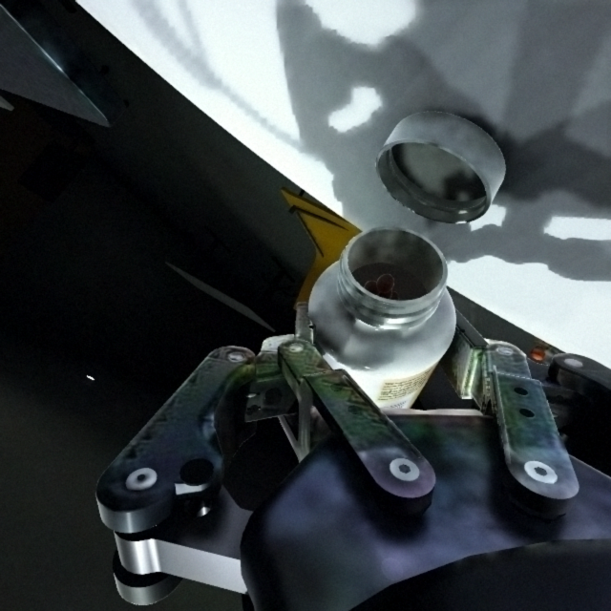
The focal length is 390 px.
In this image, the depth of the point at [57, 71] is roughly 33.2 cm.
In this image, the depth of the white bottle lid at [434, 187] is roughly 14.3 cm.
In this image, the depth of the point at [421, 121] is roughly 11.6 cm.
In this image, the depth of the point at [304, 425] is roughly 10.5 cm.
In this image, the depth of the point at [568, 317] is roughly 17.9 cm.
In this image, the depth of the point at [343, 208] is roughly 20.5 cm.
